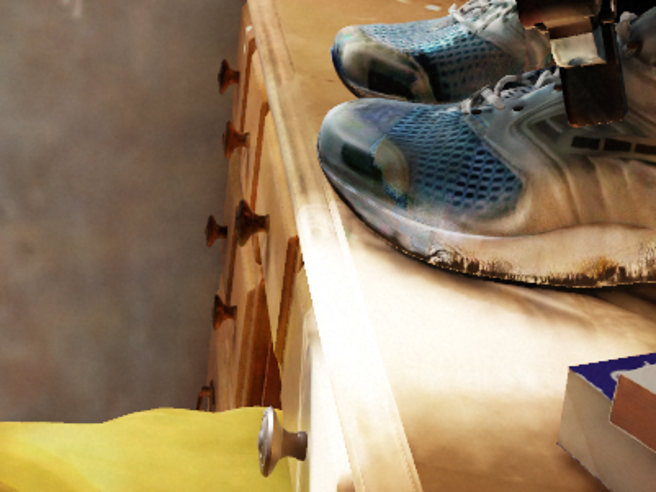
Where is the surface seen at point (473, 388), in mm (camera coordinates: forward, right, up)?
(465, 52, -51)

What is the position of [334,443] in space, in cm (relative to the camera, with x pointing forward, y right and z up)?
(51.8, 0.2, -8.0)

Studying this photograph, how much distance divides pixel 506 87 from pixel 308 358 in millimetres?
153

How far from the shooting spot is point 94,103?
132.1 cm

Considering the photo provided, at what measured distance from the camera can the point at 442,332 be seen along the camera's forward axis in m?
0.503

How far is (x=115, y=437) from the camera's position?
0.778 meters

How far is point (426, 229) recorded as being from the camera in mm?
540

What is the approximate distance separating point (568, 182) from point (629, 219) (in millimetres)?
28

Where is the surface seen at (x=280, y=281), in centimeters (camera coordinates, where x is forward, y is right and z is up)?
(73.6, -2.8, -2.1)

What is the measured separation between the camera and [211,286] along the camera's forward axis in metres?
1.422

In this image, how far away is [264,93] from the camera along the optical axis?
0.965 metres

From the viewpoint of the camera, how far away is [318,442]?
55.0 cm

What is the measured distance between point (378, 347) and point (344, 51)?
28.4 centimetres

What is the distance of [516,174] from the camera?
1.729 ft

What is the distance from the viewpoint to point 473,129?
1.789 ft
